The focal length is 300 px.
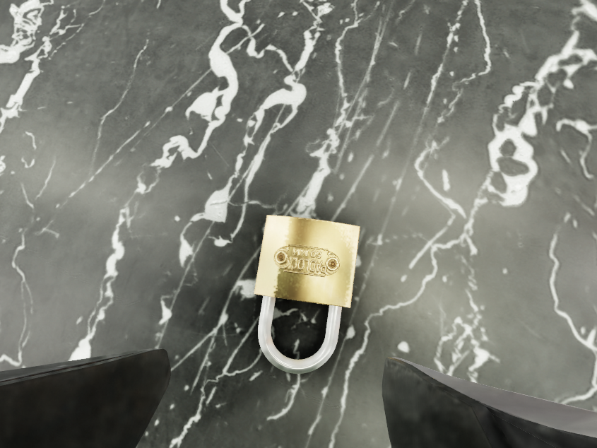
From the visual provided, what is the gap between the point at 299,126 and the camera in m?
0.17

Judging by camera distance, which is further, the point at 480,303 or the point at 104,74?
the point at 104,74

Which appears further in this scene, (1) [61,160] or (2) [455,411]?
(1) [61,160]

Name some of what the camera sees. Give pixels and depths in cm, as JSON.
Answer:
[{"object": "large brass padlock", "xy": [294, 259], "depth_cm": 14.3}]

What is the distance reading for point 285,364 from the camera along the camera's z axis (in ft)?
0.45

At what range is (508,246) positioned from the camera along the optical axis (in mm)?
146

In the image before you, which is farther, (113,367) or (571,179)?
(571,179)

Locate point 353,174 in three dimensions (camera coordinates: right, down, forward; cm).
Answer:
(3.1, -2.6, 16.5)

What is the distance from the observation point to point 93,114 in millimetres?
194

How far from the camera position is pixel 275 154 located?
173mm

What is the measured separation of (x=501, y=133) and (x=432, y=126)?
0.04m

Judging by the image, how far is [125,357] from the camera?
3.05 inches

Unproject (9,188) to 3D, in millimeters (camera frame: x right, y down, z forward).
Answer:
(-166, -20, 190)

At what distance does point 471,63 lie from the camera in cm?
17.0

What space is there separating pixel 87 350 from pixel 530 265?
23.2 cm

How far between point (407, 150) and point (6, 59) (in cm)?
25.3

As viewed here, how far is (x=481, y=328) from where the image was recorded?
0.459 feet
